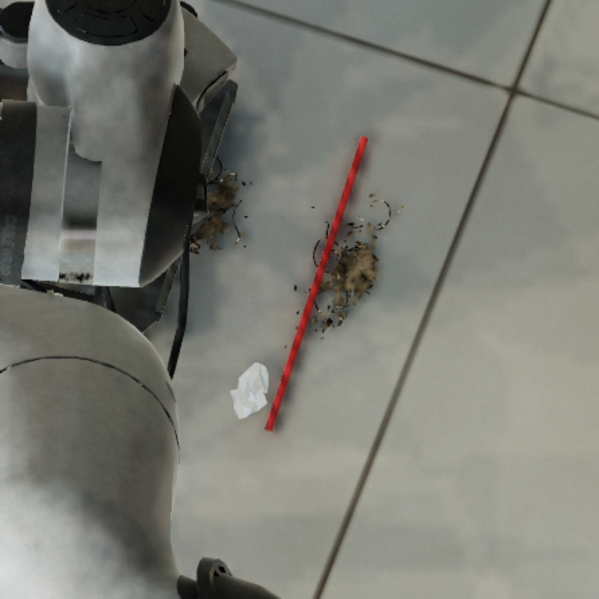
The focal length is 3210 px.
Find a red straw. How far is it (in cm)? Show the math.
Position in the image: (278, 398)
Opposite edges: (268, 430), (364, 137)
Size in pixels = √((364 − 268)² + (430 − 137)²) = 308 px
Actual size ≈ 21.4 cm
Distance from the camera = focal length × actual size / size in pixels = 3210 × 21.4 / 308 = 223.0 cm
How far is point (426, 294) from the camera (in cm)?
213.6
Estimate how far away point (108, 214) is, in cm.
172.2
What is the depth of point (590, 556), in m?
2.07
